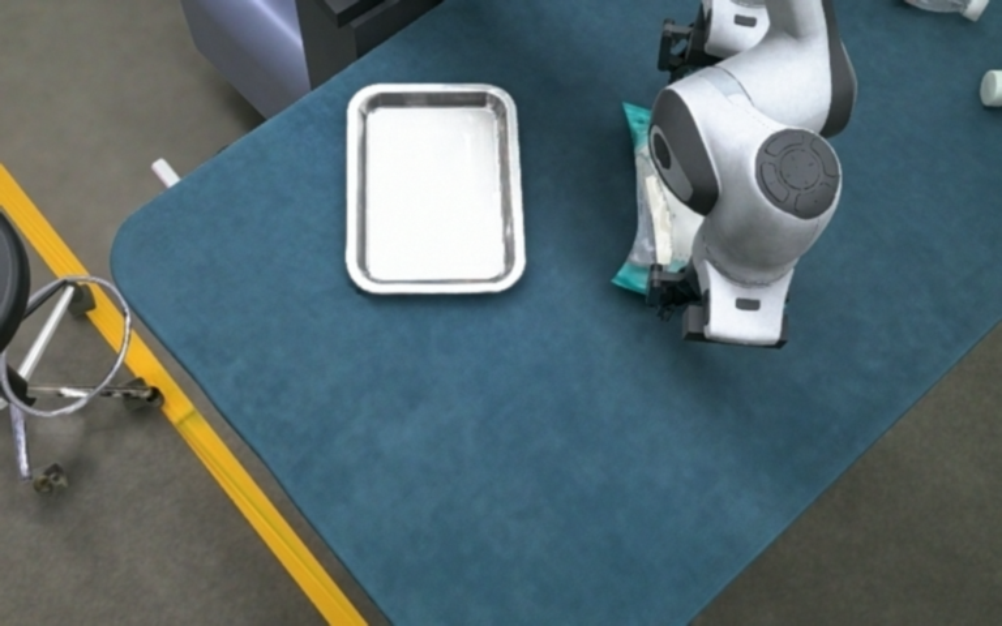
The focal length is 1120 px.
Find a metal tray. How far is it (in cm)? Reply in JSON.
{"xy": [425, 149], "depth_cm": 126.0}
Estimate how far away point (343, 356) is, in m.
1.162
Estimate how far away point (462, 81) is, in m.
1.299
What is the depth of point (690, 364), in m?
1.180
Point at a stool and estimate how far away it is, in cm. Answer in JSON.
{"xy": [12, 266], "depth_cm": 139.4}
